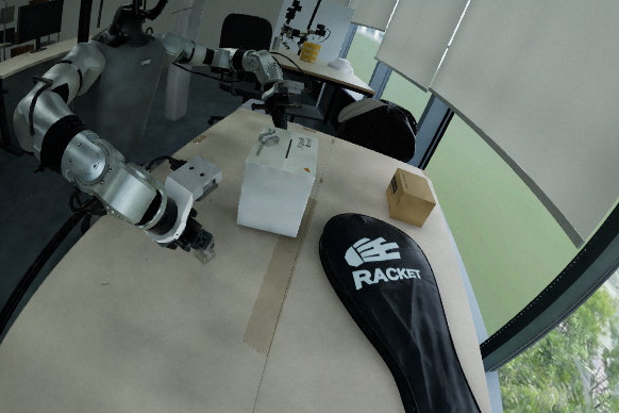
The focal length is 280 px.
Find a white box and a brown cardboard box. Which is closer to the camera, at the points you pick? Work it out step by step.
White box: at (271, 174), depth ≈ 45.8 cm
Brown cardboard box: at (403, 191), depth ≈ 67.8 cm
Comparison: 45.8 < 67.8
Answer: white box
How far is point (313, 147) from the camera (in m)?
0.558
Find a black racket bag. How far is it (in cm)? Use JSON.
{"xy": [412, 324], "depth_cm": 44.0}
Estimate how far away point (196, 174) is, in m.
0.315
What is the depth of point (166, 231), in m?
0.284
